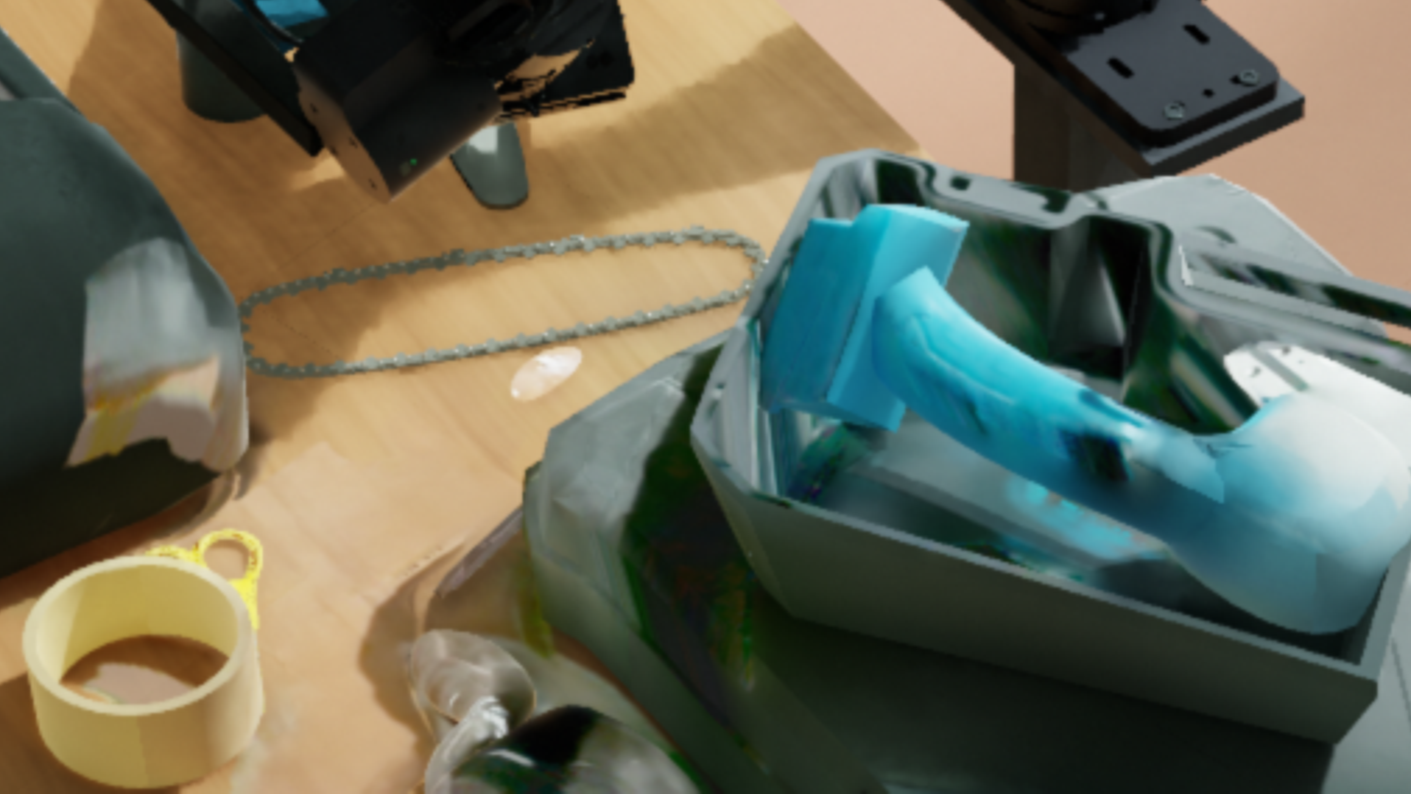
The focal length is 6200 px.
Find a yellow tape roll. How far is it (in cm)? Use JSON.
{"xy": [146, 599], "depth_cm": 237.8}
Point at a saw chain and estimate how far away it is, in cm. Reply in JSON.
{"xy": [269, 370], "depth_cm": 250.5}
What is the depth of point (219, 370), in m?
2.40
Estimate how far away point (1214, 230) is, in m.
2.46
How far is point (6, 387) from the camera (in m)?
2.36
